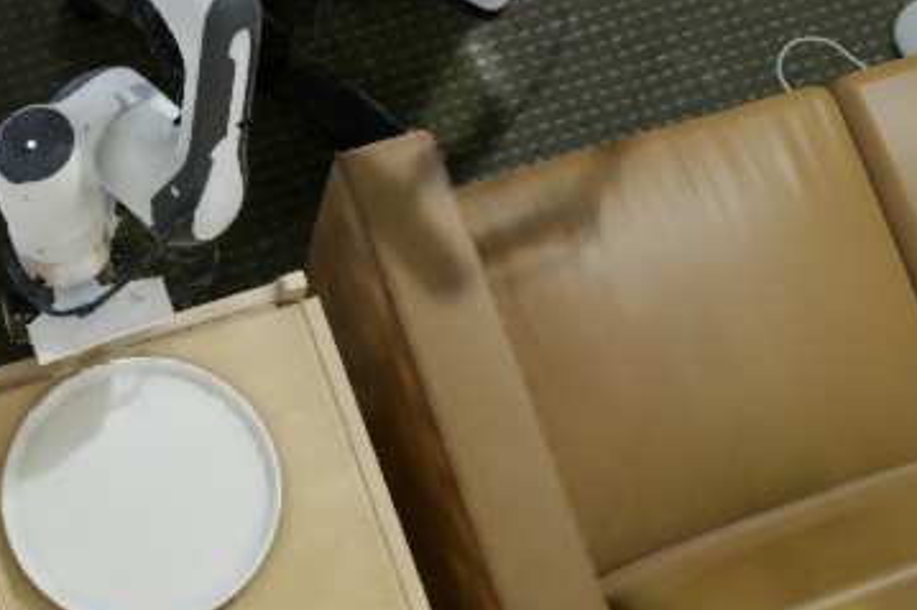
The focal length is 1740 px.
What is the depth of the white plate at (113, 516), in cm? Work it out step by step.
Actual span ≈ 26.5 cm
Edges: (42, 591), (238, 395)
Span in the image = √((238 - 42)² + (591 - 395)²) = 277 px
Distance from the camera = focal length × actual span / span in the image = 1740 × 26.5 / 277 = 166.5 cm
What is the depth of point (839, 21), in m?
2.706
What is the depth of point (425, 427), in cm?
182.2
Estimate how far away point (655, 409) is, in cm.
203.6
